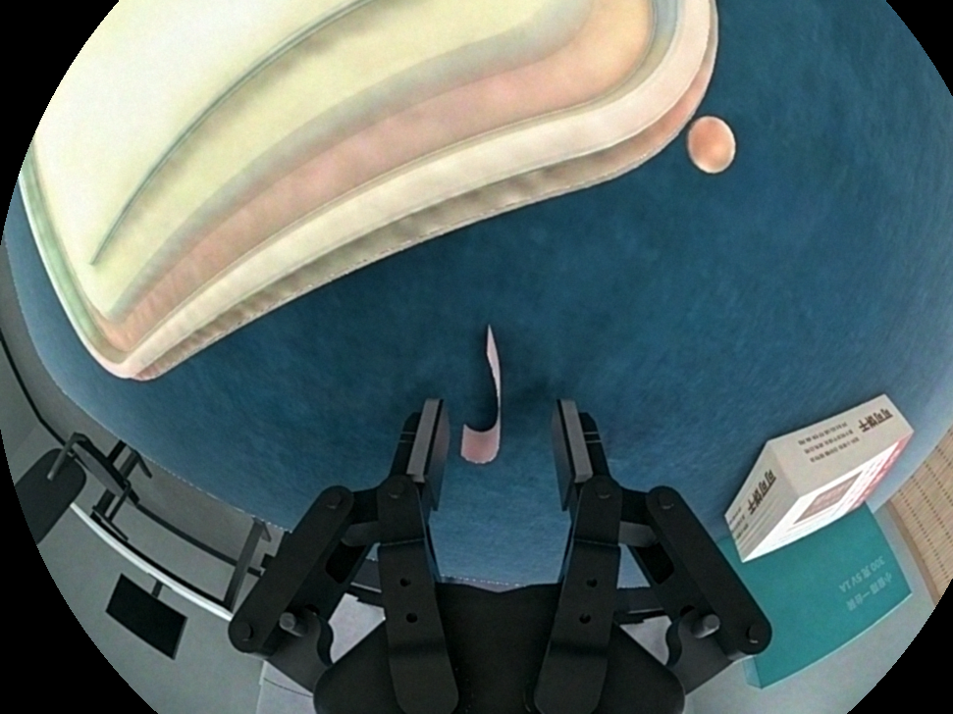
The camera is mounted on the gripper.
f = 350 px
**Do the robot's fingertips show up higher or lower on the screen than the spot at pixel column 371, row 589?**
higher

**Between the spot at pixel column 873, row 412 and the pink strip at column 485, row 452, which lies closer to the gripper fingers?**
pink strip at column 485, row 452

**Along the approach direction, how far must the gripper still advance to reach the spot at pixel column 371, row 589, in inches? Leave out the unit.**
0.9

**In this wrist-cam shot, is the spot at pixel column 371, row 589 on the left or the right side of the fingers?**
left

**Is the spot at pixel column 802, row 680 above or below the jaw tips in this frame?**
below

